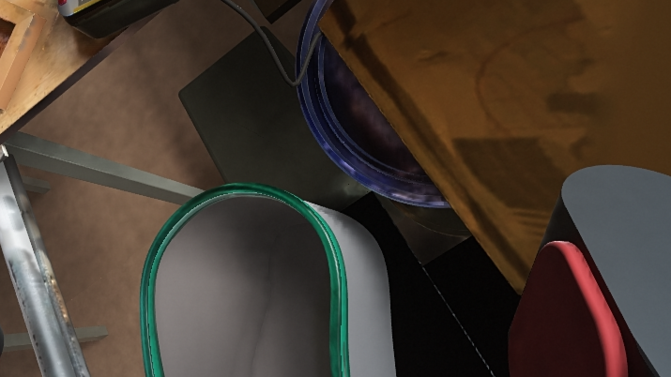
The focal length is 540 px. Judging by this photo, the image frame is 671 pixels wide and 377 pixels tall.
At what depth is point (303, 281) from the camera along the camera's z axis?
29.50 inches

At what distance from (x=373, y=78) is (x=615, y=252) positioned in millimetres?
459

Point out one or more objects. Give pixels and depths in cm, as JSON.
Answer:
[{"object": "green rimmed bucket", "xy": [292, 322], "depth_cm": 74.4}]

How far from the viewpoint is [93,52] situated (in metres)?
0.507

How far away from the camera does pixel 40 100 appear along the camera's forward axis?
518mm

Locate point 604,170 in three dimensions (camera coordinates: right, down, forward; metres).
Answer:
(0.047, -0.003, 0.100)

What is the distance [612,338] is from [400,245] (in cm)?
65.8

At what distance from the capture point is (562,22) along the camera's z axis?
48.6 cm

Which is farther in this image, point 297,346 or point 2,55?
point 297,346

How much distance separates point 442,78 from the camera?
50.8 cm

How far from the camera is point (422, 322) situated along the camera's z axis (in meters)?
0.703

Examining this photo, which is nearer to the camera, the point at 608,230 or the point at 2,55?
the point at 608,230

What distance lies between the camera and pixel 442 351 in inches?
27.16

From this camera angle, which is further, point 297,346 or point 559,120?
point 297,346

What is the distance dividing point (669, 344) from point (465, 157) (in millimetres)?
429

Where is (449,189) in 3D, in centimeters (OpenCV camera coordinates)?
(9.9, 0.1, 48.9)

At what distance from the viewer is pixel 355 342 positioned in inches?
21.03

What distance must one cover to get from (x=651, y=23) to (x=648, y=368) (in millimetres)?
480
